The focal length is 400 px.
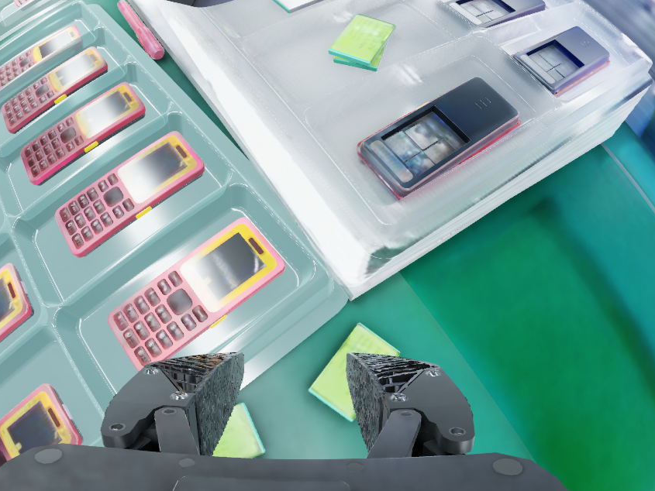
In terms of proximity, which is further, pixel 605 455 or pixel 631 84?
pixel 631 84

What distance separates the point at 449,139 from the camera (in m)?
0.26

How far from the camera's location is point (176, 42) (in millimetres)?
347

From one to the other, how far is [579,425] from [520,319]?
100 mm

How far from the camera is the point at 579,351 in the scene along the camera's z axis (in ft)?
0.90

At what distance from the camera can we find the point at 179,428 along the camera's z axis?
8.4cm

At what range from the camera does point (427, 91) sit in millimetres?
281

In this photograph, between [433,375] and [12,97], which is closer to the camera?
[433,375]

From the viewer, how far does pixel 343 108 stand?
0.891 ft

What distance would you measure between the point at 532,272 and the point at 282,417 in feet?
0.72

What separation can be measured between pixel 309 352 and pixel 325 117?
6.27 inches

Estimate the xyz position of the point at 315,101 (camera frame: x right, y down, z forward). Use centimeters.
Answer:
(-0.7, -9.6, 25.7)

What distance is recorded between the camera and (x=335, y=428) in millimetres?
236

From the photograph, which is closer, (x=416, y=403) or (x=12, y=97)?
(x=416, y=403)

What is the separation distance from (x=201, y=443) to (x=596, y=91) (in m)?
0.35

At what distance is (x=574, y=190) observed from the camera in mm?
339

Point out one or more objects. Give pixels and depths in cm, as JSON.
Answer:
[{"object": "red phone", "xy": [154, 317], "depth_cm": 23.7}, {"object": "green battery", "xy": [360, 39], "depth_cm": 28.8}]

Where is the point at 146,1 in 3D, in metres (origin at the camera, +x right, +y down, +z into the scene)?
(-0.205, -0.290, 0.379)
